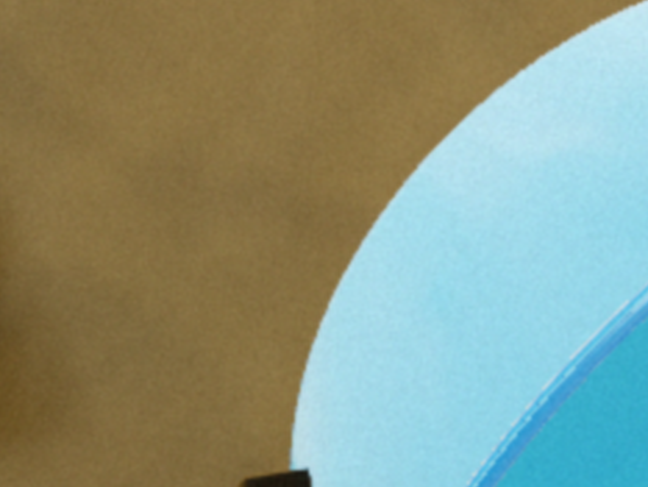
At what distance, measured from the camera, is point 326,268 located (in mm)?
211

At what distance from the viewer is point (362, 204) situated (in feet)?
0.681

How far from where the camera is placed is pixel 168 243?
0.200 m

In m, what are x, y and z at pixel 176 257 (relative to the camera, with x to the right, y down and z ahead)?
(-0.025, 0.002, 0.202)

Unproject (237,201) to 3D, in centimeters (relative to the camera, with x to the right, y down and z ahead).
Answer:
(-1.4, -0.7, 20.0)

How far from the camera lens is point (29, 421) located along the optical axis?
208mm

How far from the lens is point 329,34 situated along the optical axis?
19.2 cm

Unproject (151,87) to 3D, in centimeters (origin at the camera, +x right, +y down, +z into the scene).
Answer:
(-2.7, -2.4, 18.7)

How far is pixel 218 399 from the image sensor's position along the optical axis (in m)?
0.217

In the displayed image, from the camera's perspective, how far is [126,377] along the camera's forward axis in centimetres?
21.0

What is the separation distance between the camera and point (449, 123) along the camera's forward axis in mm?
205

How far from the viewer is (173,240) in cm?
20.0
